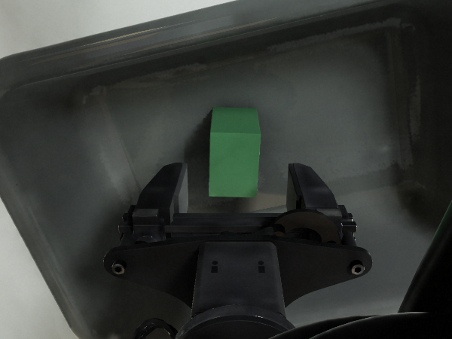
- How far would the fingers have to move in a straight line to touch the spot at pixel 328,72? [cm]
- About 8.1 centimetres
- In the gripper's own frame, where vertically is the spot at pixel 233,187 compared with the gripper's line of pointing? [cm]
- Down 0.7 centimetres
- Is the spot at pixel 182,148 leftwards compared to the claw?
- Yes
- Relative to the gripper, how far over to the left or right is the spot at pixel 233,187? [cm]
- Left 0.2 centimetres
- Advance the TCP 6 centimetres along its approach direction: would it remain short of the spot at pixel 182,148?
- No
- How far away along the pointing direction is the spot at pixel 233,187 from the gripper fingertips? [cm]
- About 0.5 centimetres
